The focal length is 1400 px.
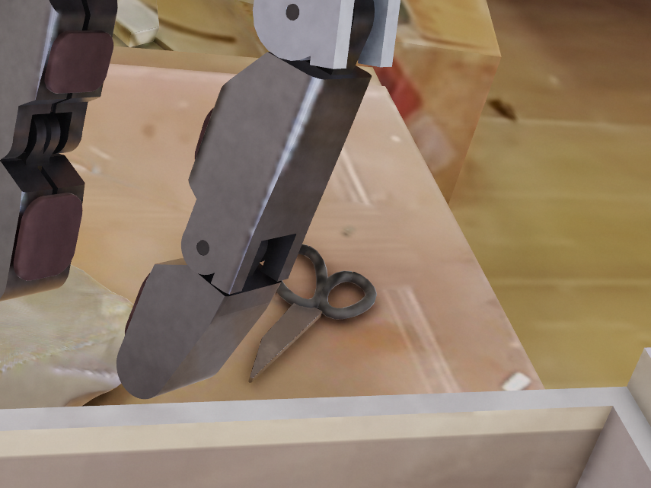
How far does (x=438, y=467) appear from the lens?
57.4 cm

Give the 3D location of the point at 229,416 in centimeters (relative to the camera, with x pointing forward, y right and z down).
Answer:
(52.7, -3.6, 6.5)

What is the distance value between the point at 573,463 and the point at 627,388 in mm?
39

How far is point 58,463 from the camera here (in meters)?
0.515

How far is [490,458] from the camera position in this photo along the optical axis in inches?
22.81

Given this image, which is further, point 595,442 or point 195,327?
point 595,442

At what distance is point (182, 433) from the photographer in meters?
0.522

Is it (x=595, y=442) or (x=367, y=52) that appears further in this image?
(x=595, y=442)

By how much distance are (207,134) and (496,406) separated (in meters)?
0.193

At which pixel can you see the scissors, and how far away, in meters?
(278, 334), 0.813 meters

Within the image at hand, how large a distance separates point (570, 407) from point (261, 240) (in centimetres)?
19.2

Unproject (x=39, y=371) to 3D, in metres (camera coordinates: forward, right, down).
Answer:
(0.706, -0.145, 0.065)

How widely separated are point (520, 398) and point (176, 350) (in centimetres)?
17.5

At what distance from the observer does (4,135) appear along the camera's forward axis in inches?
18.89

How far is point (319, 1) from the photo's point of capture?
40.8 centimetres

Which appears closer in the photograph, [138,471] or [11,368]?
[138,471]

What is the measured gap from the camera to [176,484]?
0.539 m

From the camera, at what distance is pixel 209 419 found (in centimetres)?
52.3
